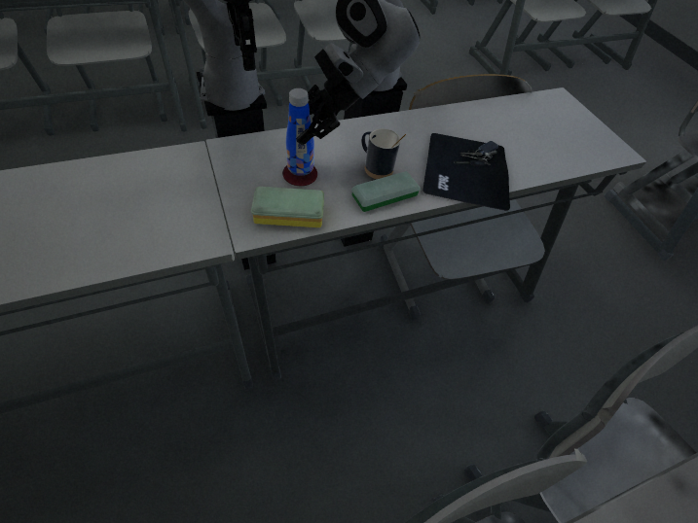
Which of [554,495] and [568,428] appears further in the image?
[554,495]

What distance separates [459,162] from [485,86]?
41.5 cm

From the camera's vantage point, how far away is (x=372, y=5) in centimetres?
80.8

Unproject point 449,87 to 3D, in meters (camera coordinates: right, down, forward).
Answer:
(0.321, -0.559, 1.326)

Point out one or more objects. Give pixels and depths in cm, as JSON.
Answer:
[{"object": "dark blue mug", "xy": [382, 137], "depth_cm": 105.9}, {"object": "green sponge", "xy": [396, 187], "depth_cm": 101.6}, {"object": "chair", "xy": [523, 483], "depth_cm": 75.0}, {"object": "blue drink bottle", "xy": [305, 157], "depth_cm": 99.7}]

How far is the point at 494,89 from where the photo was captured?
4.539ft

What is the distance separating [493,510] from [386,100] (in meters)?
1.189

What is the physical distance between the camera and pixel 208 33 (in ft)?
3.374

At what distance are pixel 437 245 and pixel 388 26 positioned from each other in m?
0.754

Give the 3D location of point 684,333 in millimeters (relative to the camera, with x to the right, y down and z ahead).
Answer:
(680, 147, 838)

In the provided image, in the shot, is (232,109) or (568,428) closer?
(568,428)

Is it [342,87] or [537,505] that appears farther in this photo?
[537,505]

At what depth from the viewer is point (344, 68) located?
84.8 centimetres

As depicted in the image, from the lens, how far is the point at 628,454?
1.073m

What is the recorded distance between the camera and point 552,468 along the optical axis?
0.699 meters

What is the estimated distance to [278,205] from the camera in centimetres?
93.3

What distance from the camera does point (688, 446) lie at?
110.1cm

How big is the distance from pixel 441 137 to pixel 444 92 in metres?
0.227
